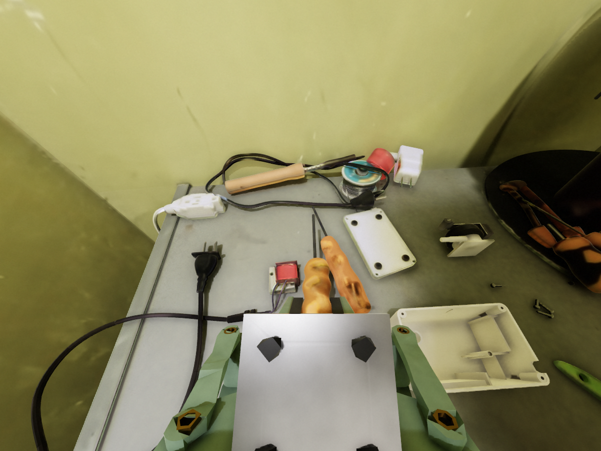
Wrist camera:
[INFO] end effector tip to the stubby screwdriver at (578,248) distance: 0.29 m
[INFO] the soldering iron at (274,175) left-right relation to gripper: Left
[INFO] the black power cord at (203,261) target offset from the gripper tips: Left by 0.12 m; up by 0.03 m; forward by 0.06 m
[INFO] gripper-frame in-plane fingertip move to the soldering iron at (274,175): Left by 0.06 m; up by 0.13 m
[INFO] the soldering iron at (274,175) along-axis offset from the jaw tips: 0.15 m
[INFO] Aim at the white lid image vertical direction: Up
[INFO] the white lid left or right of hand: Right
